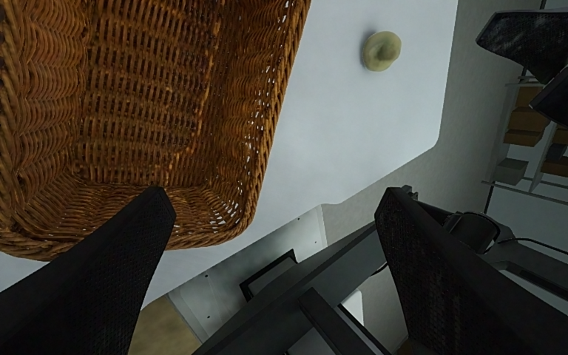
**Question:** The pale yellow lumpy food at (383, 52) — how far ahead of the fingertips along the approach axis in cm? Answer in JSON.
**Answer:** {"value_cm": 33.6}

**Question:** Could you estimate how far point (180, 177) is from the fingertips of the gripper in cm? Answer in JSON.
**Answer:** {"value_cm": 19.5}

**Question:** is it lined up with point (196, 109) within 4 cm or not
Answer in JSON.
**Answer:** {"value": false}

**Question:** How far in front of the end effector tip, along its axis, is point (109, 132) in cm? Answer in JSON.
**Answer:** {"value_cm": 11.5}

